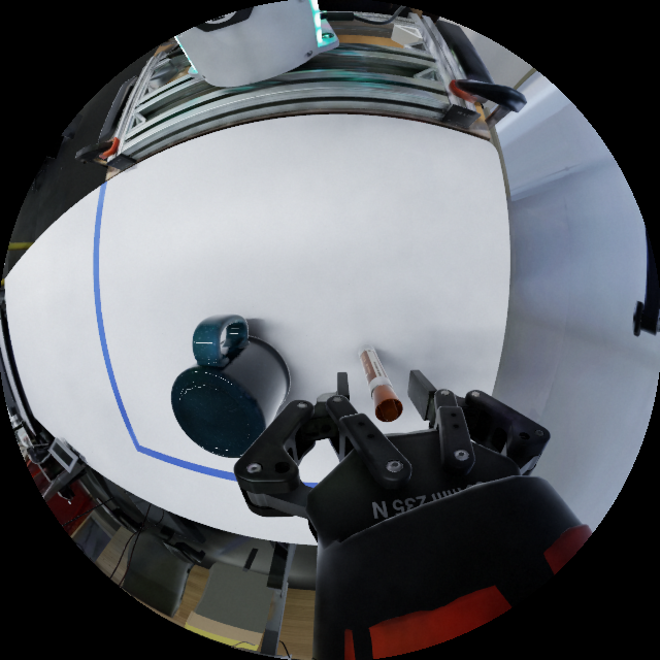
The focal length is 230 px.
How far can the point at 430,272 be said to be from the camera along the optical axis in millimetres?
225

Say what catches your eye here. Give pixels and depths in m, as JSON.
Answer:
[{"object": "orange brown marker", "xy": [372, 373], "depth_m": 0.173}, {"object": "dark teal mug", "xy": [217, 418], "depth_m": 0.170}]

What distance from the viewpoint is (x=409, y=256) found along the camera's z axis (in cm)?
22.2

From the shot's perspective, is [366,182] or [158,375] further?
[158,375]

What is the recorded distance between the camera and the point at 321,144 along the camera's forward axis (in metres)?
0.195

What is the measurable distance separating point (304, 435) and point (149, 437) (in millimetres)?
399

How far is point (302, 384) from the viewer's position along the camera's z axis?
0.843 ft

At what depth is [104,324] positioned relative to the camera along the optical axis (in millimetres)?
249

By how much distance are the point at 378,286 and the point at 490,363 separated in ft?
0.600

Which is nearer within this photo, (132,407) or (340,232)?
(340,232)

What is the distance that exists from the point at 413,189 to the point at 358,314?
152 millimetres

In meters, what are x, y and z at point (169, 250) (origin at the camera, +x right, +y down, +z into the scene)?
(-0.199, -0.099, 0.224)

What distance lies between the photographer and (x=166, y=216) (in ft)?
0.701

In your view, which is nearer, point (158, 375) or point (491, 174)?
point (491, 174)

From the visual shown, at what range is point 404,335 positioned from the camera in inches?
9.49

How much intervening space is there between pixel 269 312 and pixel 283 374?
0.068 metres

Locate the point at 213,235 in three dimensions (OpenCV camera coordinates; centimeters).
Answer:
(-13.1, -10.6, 22.1)

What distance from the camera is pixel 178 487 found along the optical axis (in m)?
0.327
